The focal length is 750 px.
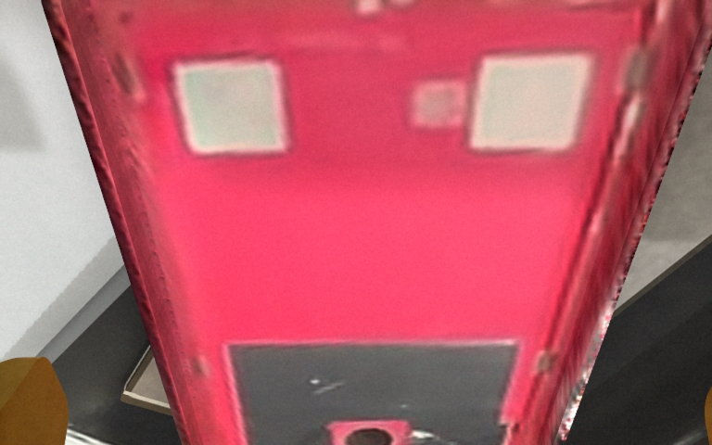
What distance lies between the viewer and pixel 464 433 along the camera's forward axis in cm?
16.0

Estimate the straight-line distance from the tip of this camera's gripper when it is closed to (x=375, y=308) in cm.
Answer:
2.5

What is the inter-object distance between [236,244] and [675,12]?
7.1cm

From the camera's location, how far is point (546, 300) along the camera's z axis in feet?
0.426

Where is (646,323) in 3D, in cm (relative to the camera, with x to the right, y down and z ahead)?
(5.5, 1.9, 14.1)

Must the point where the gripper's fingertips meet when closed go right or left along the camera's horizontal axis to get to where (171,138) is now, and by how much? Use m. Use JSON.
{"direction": "left", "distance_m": 0.031}

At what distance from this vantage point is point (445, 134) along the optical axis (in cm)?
10.5

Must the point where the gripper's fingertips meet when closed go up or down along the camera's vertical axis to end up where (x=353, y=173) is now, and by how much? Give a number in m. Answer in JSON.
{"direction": "up", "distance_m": 0.028}

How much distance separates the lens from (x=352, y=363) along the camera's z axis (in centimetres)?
14.3

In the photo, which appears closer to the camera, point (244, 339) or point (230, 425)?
point (244, 339)

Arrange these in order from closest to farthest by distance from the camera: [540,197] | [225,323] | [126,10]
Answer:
1. [126,10]
2. [540,197]
3. [225,323]

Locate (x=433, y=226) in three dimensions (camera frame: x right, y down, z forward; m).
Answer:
(0.012, 0.001, 0.118)

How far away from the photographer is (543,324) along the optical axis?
13.4 cm

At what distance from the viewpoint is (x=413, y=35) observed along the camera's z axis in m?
0.094

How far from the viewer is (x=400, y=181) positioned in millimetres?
111

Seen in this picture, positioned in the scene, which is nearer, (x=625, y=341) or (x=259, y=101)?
(x=259, y=101)

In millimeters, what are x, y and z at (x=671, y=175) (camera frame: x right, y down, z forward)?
(47, -7, 112)

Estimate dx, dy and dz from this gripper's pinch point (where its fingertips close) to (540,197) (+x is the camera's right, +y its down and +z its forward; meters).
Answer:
(0.023, -0.025, 0.005)

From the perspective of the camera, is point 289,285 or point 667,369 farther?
point 667,369

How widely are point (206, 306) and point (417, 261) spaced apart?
38mm

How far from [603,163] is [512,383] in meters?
0.056

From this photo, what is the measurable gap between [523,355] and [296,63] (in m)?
0.074

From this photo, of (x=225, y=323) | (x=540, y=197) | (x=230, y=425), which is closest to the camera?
(x=540, y=197)

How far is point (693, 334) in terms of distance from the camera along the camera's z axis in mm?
143

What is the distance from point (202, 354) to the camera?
0.464 ft

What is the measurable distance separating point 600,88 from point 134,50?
0.200 feet
